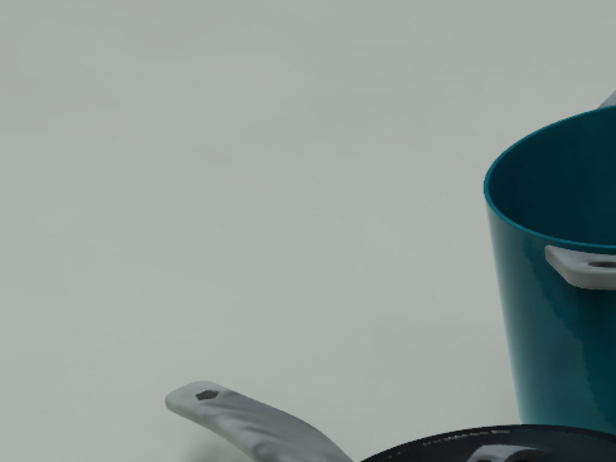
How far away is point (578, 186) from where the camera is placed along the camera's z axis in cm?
154.4

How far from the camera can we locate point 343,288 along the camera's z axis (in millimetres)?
1639

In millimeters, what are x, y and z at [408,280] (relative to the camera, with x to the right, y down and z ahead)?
(34, 16, 1639)

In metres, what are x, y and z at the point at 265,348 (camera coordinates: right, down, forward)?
(-0.014, 0.038, 1.603)

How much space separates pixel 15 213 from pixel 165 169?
59 mm

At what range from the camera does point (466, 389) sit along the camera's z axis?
1558mm

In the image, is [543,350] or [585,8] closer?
[543,350]

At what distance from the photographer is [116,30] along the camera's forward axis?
187.8cm

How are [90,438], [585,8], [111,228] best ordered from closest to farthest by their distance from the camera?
[90,438], [111,228], [585,8]

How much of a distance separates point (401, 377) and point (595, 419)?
0.112 meters

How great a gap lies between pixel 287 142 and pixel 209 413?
27.2cm

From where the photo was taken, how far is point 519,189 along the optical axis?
5.006ft

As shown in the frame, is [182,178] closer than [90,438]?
No

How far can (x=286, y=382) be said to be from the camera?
1.578 m

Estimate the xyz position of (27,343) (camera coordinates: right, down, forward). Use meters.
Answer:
(-0.093, 0.037, 1.628)

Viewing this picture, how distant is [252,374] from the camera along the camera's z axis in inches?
62.44

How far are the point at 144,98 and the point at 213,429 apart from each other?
0.333 metres

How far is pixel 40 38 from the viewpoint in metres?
1.880

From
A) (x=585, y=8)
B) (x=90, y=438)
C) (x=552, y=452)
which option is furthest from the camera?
(x=585, y=8)

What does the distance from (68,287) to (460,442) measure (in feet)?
0.853

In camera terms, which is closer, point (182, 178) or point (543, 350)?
point (543, 350)

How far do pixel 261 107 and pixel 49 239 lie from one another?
12.4 centimetres

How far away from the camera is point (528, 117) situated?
175.5 centimetres
